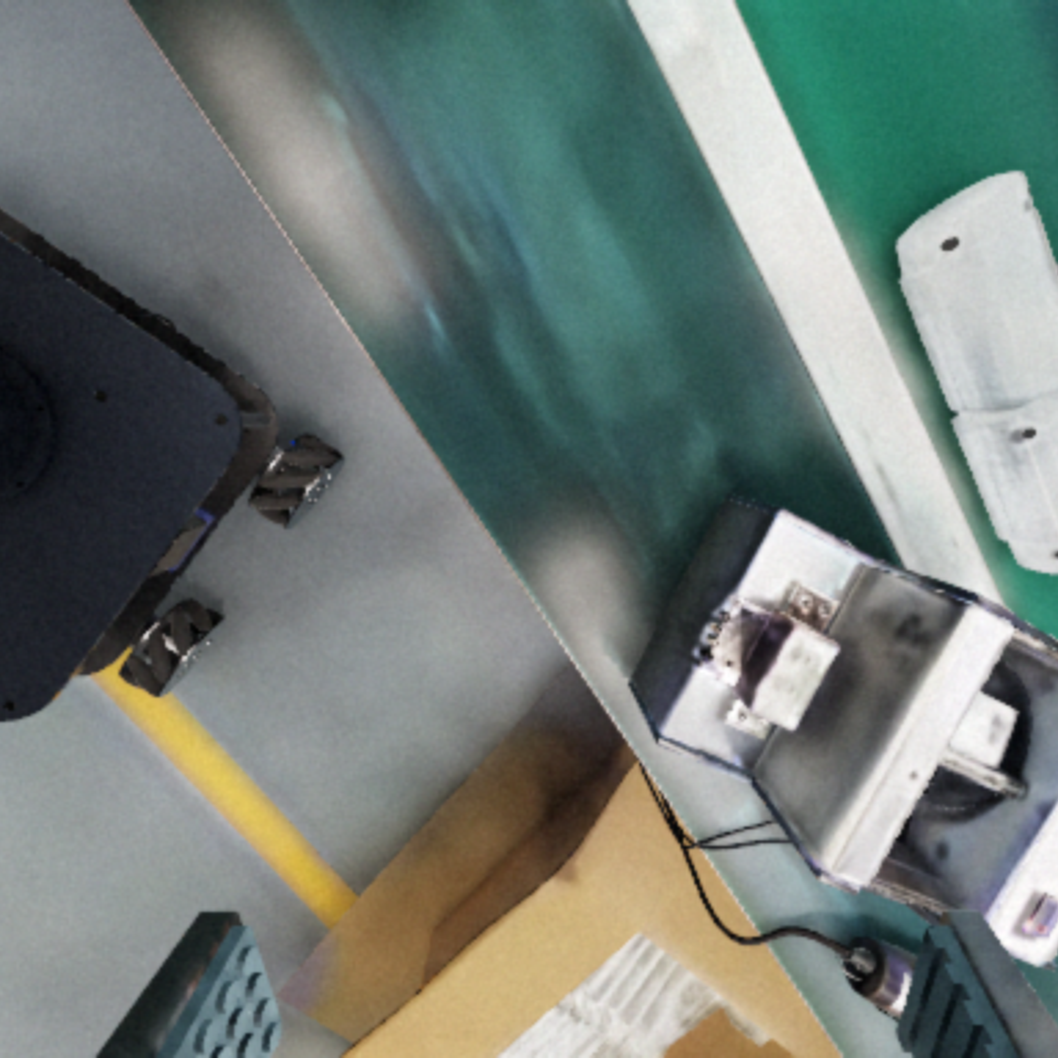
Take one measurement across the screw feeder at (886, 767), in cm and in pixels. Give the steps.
Physical span ≈ 12.6 cm
Opposite edges: (836, 886), (964, 589)
Apparent span = sqrt((964 - 836)^2 + (886 - 589)^2) = 323 px
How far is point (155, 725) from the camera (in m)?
1.027
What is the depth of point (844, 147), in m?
0.337
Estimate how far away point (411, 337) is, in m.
0.311
